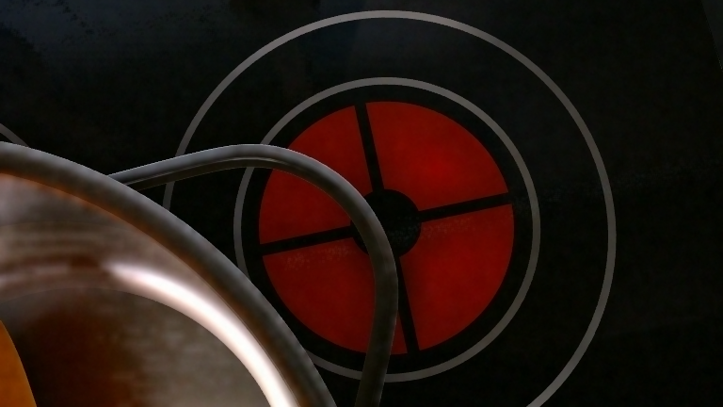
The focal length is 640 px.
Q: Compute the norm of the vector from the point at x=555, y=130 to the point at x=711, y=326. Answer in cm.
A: approx. 4.8 cm
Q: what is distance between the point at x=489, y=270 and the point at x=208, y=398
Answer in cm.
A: approx. 6.0 cm
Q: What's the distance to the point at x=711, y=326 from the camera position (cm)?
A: approx. 12.3 cm
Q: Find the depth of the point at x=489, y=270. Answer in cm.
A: approx. 12.6 cm
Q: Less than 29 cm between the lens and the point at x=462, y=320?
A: yes
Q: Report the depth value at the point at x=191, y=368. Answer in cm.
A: approx. 12.3 cm
